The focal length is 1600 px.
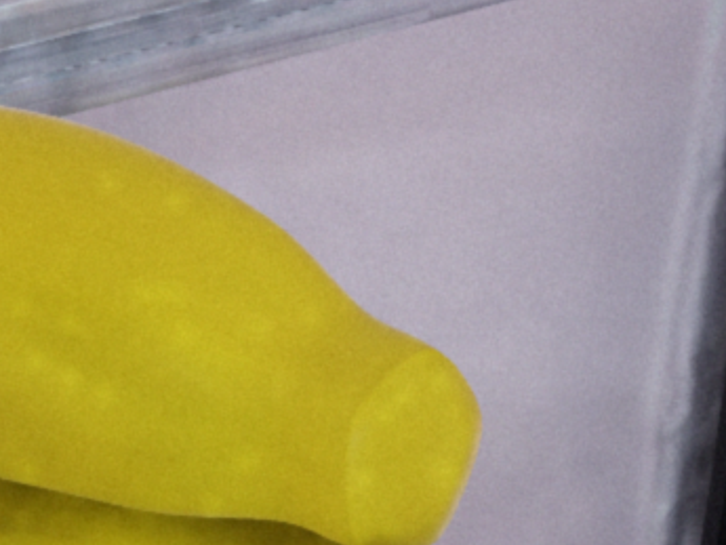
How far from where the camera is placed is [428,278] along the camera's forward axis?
49.7 centimetres

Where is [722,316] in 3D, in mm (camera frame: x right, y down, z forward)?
(127, 16, 567)

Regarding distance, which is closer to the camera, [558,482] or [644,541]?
[558,482]

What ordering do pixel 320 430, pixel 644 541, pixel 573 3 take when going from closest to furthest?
pixel 320 430 → pixel 573 3 → pixel 644 541

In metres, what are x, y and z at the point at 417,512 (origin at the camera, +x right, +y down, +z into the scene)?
(0.004, 0.018, 0.123)

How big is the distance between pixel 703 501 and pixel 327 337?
527 mm

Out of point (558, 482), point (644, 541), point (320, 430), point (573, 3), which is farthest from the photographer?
point (644, 541)

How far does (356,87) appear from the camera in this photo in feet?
1.443

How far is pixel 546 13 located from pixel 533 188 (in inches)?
2.45

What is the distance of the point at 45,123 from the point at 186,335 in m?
0.027

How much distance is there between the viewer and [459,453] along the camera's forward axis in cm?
12.5

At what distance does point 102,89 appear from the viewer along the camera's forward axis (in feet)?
1.138

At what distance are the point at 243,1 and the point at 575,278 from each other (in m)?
0.201

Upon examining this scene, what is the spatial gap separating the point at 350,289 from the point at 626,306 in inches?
4.30

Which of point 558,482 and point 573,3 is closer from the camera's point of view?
point 573,3

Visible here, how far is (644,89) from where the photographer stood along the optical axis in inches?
19.16

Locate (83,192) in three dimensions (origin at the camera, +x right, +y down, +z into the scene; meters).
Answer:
(-0.023, -0.007, 0.132)

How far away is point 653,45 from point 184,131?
0.148m

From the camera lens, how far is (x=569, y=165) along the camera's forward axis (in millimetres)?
493

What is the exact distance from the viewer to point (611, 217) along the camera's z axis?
514mm

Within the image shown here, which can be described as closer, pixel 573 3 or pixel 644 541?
pixel 573 3

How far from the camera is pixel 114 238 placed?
0.423 ft

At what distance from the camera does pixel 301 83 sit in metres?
0.431
